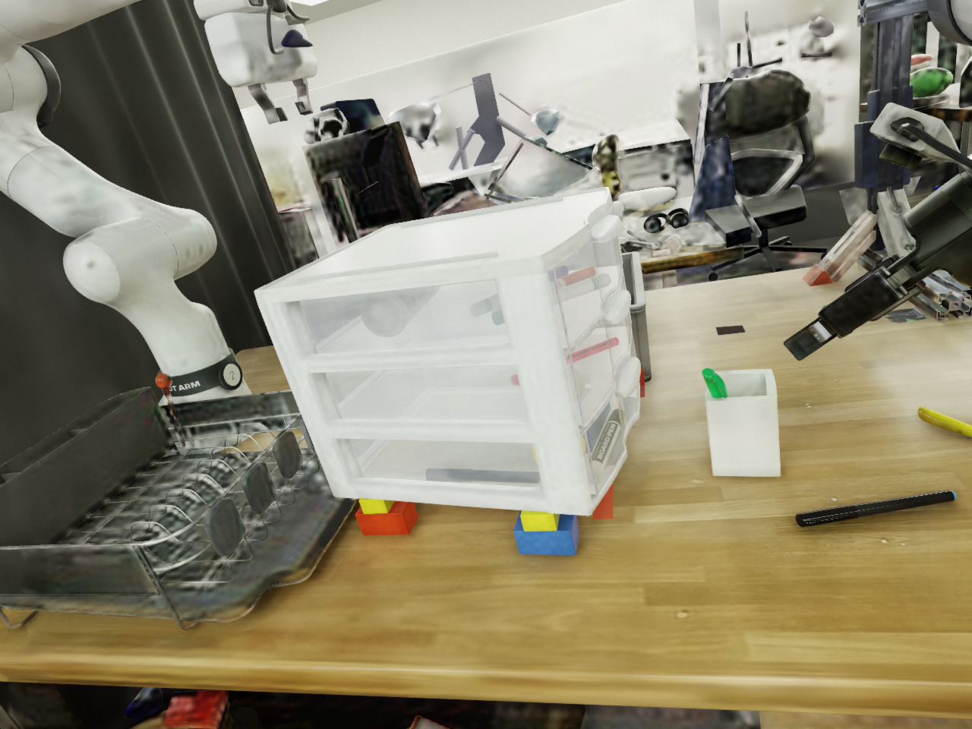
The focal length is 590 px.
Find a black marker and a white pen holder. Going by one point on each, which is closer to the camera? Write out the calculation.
Black marker: at (914, 499), depth: about 54.1 cm
White pen holder: at (747, 421), depth: about 60.8 cm
Comparison: 54.1 < 60.8
Closer: black marker
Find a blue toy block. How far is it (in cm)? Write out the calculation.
Position in the image: (543, 531)
Opposite edges: (513, 532), (579, 533)
Size in pixels = sqrt((579 - 513)^2 + (533 - 532)^2) = 66 px
Actual size: about 6.8 cm
Depth = focal length * actual size / size in pixels = 590 * 6.8 / 66 = 60.8 cm
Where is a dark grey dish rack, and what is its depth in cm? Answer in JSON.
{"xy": [83, 492], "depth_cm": 76.8}
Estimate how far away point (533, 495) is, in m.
0.57
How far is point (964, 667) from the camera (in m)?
0.41
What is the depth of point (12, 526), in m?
0.68
